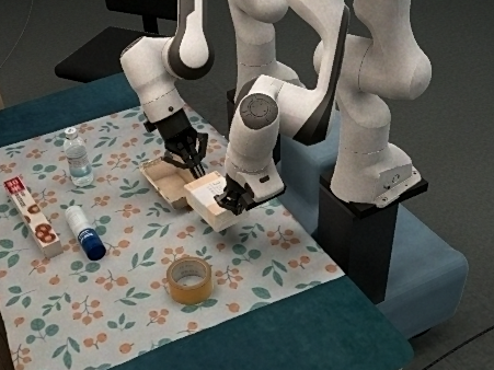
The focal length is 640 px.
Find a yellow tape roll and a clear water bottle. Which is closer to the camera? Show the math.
Yellow tape roll: pixel (182, 265), depth ~ 142.1 cm
Clear water bottle: pixel (77, 149), depth ~ 165.2 cm
Depths: 142.1 < 165.2
Closer: yellow tape roll
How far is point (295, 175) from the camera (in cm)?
186.0
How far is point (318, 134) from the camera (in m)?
1.19
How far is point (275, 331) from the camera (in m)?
1.31
